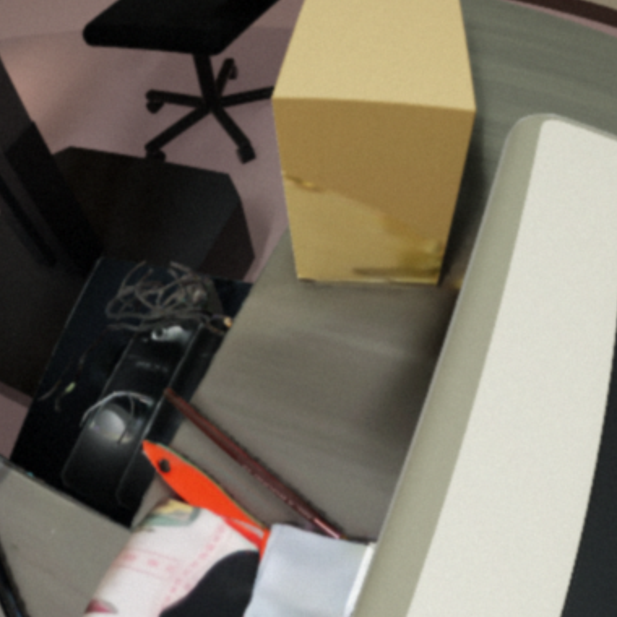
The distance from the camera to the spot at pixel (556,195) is 21cm.
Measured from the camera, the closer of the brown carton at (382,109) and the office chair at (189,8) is the brown carton.
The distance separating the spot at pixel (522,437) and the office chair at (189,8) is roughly 136cm.
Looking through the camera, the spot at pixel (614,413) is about 16cm away.
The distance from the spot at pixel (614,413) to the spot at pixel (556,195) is 10cm.
